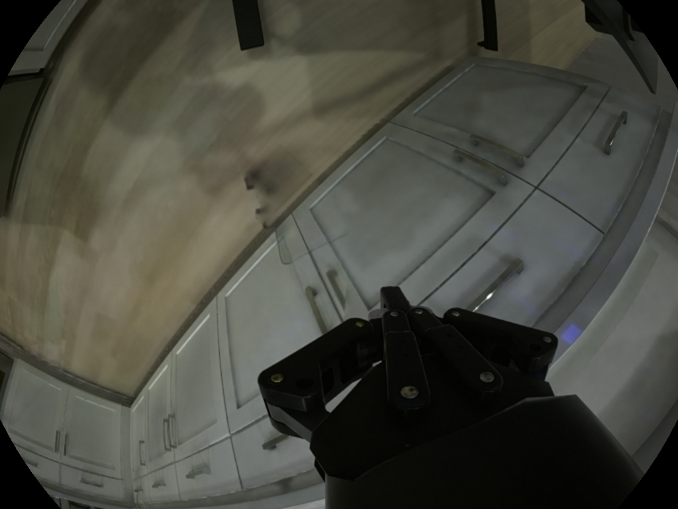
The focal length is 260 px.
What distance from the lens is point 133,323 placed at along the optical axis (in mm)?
1019

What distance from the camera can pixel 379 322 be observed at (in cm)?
12.6

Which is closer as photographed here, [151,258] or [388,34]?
[388,34]

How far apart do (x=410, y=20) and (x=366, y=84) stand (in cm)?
34.3

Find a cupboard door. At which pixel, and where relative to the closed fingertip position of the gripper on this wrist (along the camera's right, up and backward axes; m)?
(489, 118), offset (0.376, 0.400, -0.388)

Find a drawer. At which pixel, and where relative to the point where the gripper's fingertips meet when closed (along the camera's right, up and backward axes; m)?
(605, 185), offset (0.464, 0.159, -0.120)

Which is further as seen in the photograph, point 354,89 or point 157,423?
point 157,423

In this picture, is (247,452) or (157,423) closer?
(247,452)

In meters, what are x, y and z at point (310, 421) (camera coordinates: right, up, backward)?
(-0.009, -0.053, -0.071)

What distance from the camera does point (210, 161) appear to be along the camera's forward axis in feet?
2.58

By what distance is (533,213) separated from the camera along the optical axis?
37.8 centimetres

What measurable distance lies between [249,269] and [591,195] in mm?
1013

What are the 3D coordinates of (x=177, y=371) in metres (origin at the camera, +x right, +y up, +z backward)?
(-0.746, -0.541, -0.957)

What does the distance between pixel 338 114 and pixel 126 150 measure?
30.42 inches

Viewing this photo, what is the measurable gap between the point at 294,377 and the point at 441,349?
5.3 cm

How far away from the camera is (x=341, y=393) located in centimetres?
45.2

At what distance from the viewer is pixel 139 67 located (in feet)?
1.61

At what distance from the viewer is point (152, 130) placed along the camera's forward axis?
0.64m

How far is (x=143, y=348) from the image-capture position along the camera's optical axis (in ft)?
3.72
